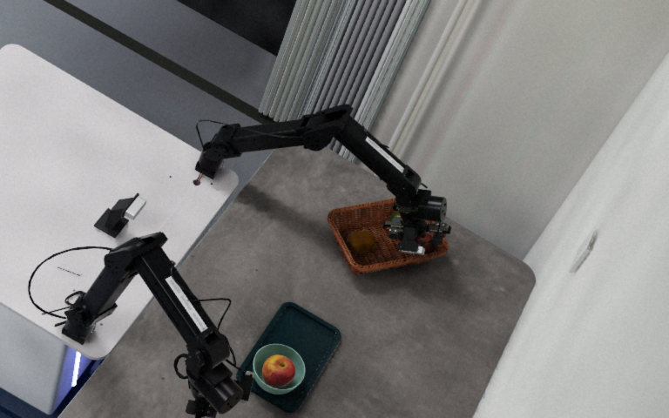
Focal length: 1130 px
- range delta the surface at (537, 169) minus the surface at (59, 147) (centimeters): 75
- the yellowish brown fruit located at (354, 241) z-depth (centimeters): 286
- the surface at (463, 277) distance from lens (centimeters): 296
- the surface at (53, 212)-the surface at (185, 293) closer to camera: surface at (185, 293)
- the surface at (129, 64) distance to camera (centimeters): 416
- distance camera to the surface at (500, 320) (centimeters): 291
